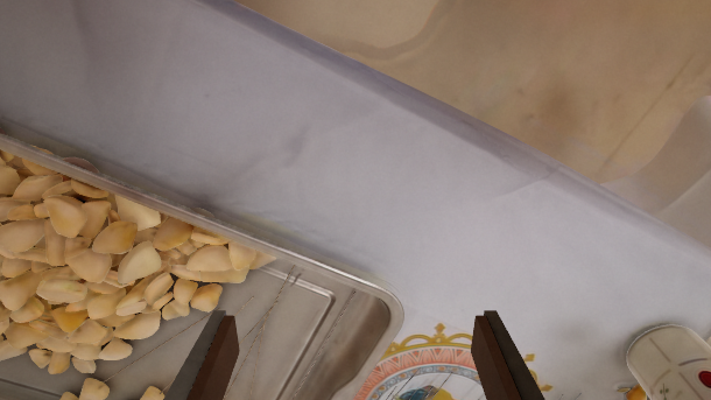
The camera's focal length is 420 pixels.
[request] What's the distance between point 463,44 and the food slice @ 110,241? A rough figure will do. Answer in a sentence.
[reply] Point 463,44 and the food slice @ 110,241 are 98 cm apart.
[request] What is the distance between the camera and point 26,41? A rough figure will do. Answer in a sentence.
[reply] The camera is separated from point 26,41 by 34 cm.
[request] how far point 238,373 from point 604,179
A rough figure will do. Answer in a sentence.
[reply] The straight-line distance between point 238,373 and point 604,179 is 120 cm.
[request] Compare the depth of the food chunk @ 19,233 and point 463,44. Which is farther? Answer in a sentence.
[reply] Measured from the camera, the farther of the food chunk @ 19,233 and point 463,44 is point 463,44.
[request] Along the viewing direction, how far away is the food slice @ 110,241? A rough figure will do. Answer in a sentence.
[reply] From where the picture was taken, the food slice @ 110,241 is about 35 cm away.
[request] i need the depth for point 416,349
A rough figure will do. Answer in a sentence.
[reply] The distance from the camera to point 416,349 comes out to 48 cm.
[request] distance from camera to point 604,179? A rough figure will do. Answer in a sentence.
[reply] From the look of it, point 604,179 is 125 cm from the camera.
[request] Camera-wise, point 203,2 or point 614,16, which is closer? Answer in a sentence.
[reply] For point 203,2 versus point 614,16, closer to the camera is point 203,2.
